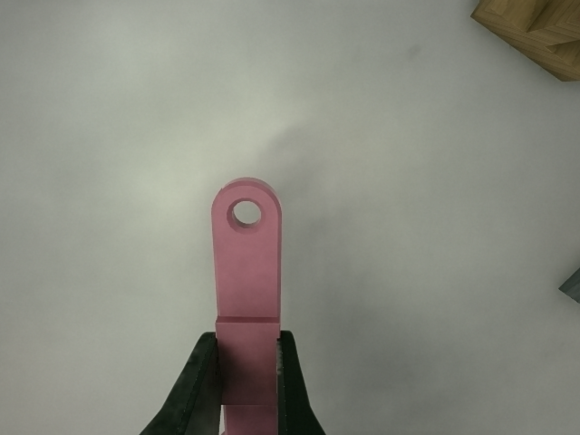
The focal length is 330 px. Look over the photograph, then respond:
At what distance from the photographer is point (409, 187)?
0.439 feet

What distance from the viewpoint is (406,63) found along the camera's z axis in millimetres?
119

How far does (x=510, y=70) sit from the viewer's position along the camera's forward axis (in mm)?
120

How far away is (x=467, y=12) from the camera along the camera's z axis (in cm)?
11.4

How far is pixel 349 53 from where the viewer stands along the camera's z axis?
117 millimetres

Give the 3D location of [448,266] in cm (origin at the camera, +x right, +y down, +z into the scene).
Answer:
(6.8, 2.1, 14.6)

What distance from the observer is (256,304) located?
0.305 feet

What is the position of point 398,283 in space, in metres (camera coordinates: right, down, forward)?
(0.047, 0.029, 0.148)

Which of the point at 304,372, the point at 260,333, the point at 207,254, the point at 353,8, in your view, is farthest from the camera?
the point at 304,372

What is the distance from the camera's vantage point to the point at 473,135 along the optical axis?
5.03 inches

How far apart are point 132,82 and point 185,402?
10.5 centimetres

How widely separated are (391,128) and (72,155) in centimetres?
12.2

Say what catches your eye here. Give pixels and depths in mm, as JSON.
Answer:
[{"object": "pink link", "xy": [256, 394], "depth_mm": 100}]

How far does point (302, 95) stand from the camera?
12.1 cm

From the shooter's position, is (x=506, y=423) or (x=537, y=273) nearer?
(x=537, y=273)

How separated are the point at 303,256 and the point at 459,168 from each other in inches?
2.79

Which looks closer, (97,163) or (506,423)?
(97,163)

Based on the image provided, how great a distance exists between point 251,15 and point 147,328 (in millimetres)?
137
